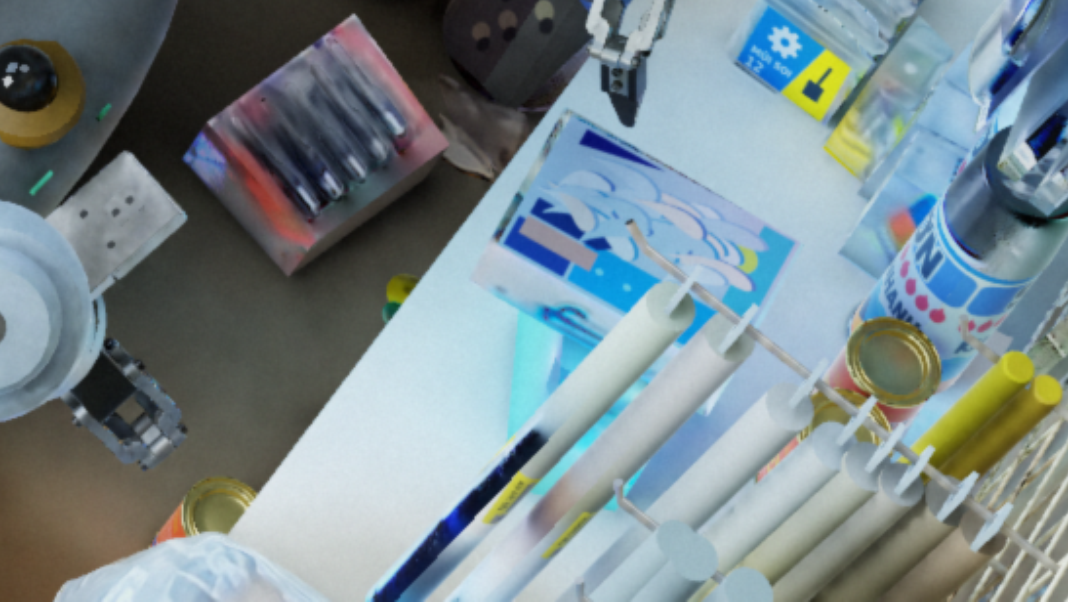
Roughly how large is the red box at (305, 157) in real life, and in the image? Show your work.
Physical span ≈ 14.4 cm
Edges: (230, 213), (405, 84)
Span in the image = √((405 - 230)² + (213 - 84)²) = 217 px
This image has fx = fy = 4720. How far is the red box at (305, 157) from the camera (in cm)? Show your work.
Distance = focal length · physical span / span in the image = 4720 · 14.4 / 217 = 313.2 cm
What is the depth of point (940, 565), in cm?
205.7
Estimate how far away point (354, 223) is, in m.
2.999
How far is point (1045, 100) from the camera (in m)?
2.318
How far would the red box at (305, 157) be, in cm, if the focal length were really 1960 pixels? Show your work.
Distance = focal length · physical span / span in the image = 1960 · 14.4 / 217 = 130.1 cm
